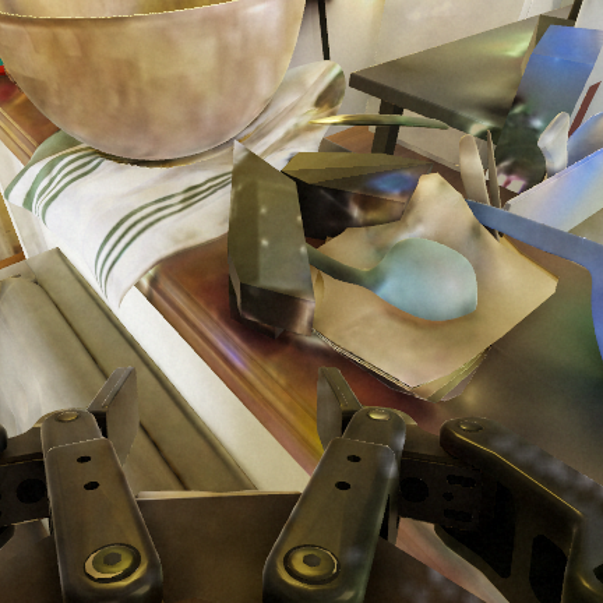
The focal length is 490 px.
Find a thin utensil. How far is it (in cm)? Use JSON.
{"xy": [363, 122], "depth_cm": 41.9}
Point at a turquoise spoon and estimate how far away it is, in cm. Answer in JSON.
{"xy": [419, 288], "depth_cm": 30.8}
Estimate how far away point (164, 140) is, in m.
0.396
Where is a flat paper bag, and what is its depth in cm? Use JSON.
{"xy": [383, 335], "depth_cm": 29.1}
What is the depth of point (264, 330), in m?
0.308
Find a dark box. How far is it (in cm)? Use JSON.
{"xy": [279, 257], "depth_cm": 29.4}
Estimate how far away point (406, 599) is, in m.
0.063
